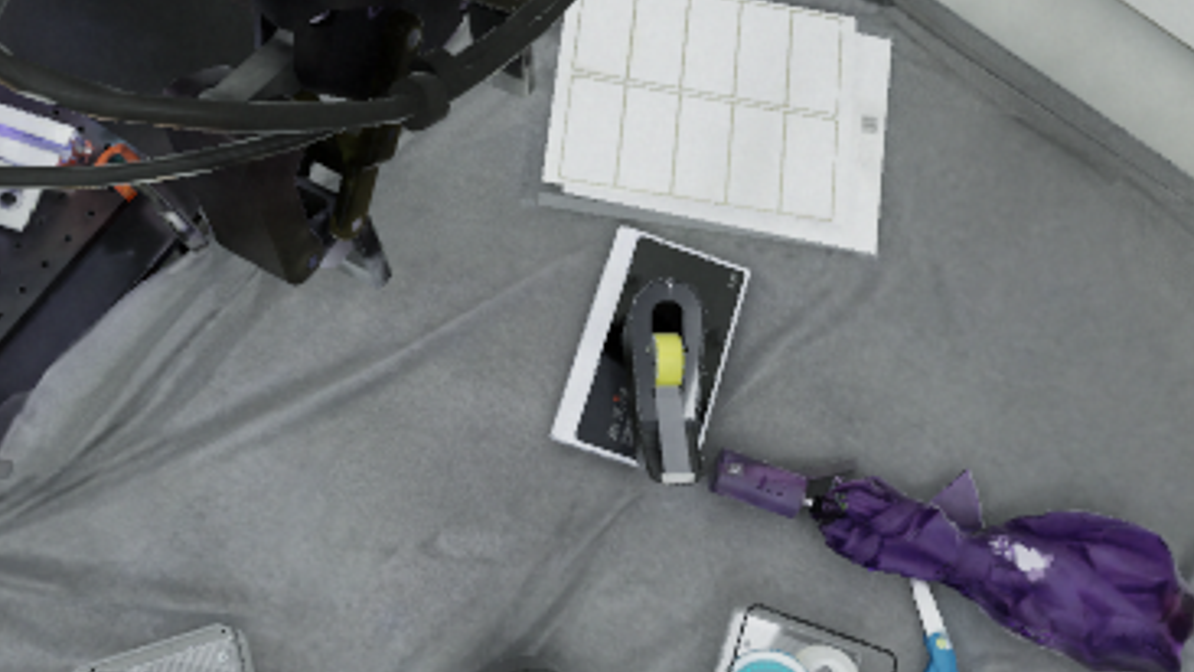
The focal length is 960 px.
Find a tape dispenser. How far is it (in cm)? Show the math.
Pixel: (660, 455)
Edge pixels: (665, 278), (665, 486)
Size in pixels = 486 − 278 = 208 px
True size ≈ 16.1 cm
Depth = focal length × true size / size in pixels = 960 × 16.1 / 208 = 74.3 cm
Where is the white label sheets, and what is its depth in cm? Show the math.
Pixel: (765, 128)
Edge pixels: (558, 73), (851, 119)
Size in pixels = √((851 − 558)² + (119 − 73)²) = 297 px
True size ≈ 27.8 cm
Depth = focal length × true size / size in pixels = 960 × 27.8 / 297 = 89.9 cm
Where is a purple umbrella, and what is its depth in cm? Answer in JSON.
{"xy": [1117, 601], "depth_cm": 76.2}
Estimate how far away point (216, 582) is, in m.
0.729
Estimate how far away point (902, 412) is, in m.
0.854
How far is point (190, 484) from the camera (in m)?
0.743
